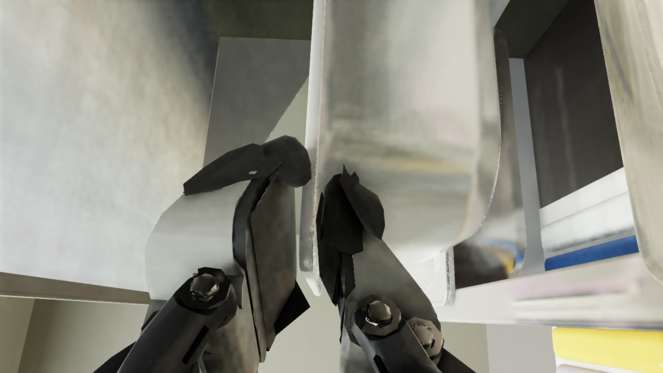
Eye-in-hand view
Depth estimate for the spot at pixel [641, 194], please. No need to be exact.
11 centimetres
Now find how far the spot at pixel [466, 211] is from the spot at pixel [347, 266]. No need to be exact.
6 centimetres
The spot at pixel [641, 194] to the spot at pixel [646, 367], how far? No need to be exact.
15 centimetres
Which has the larger distance to the camera, the spot at pixel [327, 191] or the spot at pixel [585, 363]?
the spot at pixel [585, 363]
I want to know how far the spot at pixel [646, 367] is from the camera. No need to be exact.
21 centimetres
How far is the spot at pixel [347, 266] from me, looking through this camera? No need to be exact.
10 centimetres
which of the spot at pixel [368, 207] and the spot at pixel [466, 211] does the camera see from farther away
the spot at pixel [466, 211]
